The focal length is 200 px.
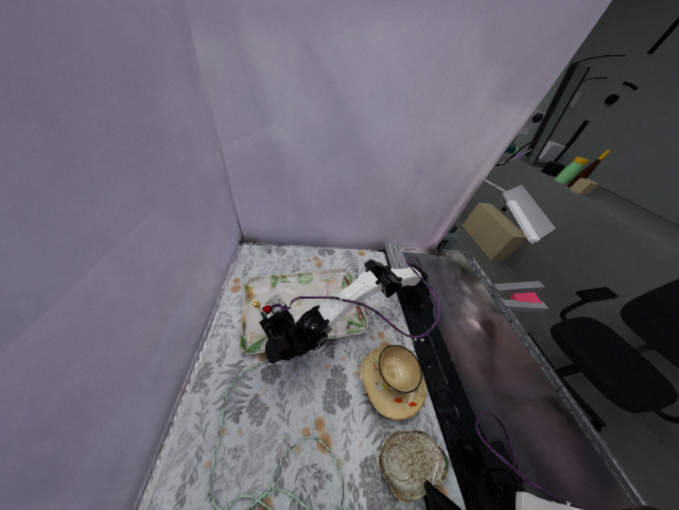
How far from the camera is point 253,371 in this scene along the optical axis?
609mm

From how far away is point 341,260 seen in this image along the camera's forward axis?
981 mm

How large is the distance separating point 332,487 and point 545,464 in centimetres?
60.2

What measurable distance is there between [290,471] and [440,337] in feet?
2.045

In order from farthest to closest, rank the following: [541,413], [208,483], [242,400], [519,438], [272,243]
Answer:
1. [272,243]
2. [541,413]
3. [519,438]
4. [242,400]
5. [208,483]

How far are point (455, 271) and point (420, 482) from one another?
843 millimetres

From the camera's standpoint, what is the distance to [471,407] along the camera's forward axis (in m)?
0.632

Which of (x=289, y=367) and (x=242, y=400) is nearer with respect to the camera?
(x=242, y=400)

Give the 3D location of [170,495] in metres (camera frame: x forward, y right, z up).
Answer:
(0.430, -0.361, -0.512)

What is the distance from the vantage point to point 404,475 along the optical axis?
0.500 m

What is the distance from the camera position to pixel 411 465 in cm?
51.2

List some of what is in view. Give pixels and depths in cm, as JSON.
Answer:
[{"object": "speckled oval dish", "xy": [416, 461], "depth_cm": 51.9}, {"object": "bowl", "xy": [400, 373], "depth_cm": 64.3}]

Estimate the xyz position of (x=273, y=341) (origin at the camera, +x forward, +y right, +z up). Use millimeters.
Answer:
(500, -164, -214)

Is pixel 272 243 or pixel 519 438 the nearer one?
pixel 519 438

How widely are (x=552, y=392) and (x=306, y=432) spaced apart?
0.847 m

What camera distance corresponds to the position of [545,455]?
57.9cm

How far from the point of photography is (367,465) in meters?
0.506

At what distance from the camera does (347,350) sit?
27.31 inches
